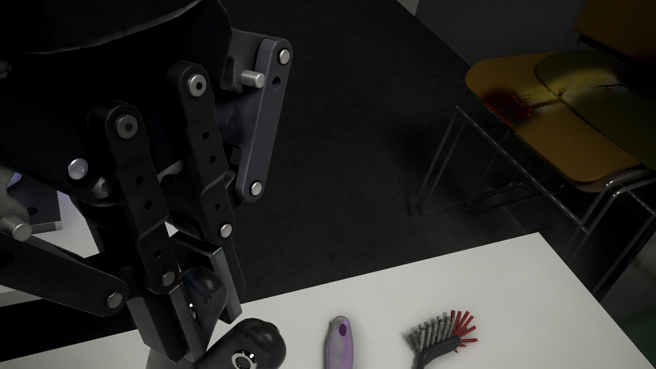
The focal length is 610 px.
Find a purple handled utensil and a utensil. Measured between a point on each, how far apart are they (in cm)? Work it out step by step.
Purple handled utensil: at (340, 329), depth ≈ 67.4 cm
Utensil: at (435, 341), depth ≈ 69.0 cm
Offset in the image plane ≈ 11.0 cm
Depth offset = 69.0 - 67.4 = 1.6 cm
Straight-line distance = √(offset in the image plane² + depth offset²) = √(11.0² + 1.6²) = 11.1 cm
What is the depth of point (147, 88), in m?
0.173
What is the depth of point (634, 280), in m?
1.608
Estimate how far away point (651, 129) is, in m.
1.397
